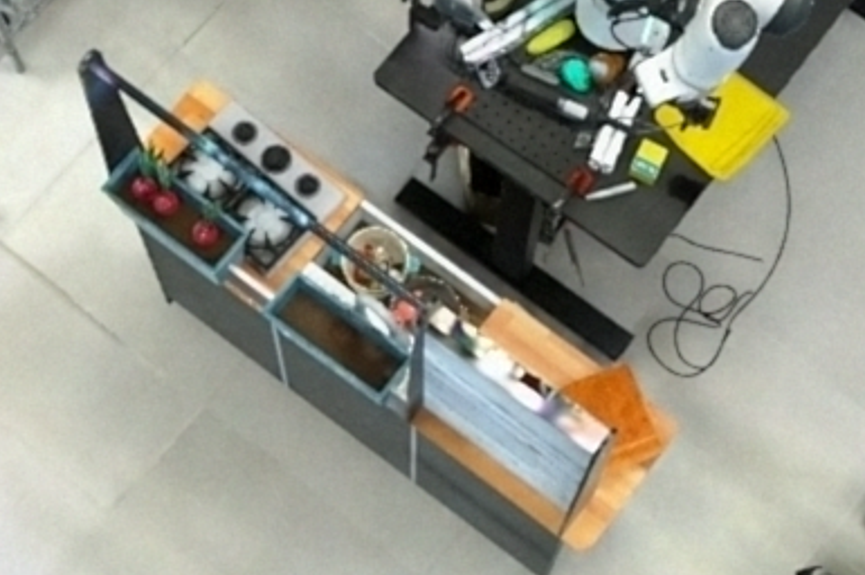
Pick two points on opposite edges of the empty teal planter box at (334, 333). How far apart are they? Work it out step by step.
Physical size ≈ 26.6 cm
Opposite edges: (278, 291), (401, 383)
Size in pixels = √((401 − 278)² + (383 − 291)²) = 154 px
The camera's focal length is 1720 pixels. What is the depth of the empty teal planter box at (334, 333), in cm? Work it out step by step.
Depth = focal length × physical size / size in pixels = 1720 × 26.6 / 154 = 297.1 cm
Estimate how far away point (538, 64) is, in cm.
307.5
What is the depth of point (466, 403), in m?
2.879
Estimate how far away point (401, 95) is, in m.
3.088
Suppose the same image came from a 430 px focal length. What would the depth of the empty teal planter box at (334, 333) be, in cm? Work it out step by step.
Depth = focal length × physical size / size in pixels = 430 × 26.6 / 154 = 74.3 cm
